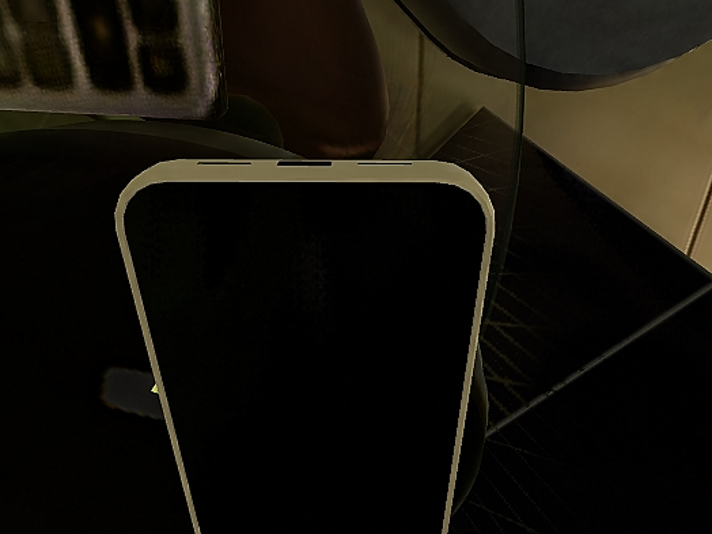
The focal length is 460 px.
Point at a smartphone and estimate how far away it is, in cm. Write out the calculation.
Location: (341, 355)
Endpoints: (156, 382), (470, 384)
Apparent size = √((470 - 156)² + (384 - 382)²) = 314 px
True size ≈ 8.1 cm
Distance = focal length × true size / apparent size = 460 × 8.1 / 314 = 11.9 cm
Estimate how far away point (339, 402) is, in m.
0.12
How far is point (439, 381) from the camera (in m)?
0.12
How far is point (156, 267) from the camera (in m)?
0.10
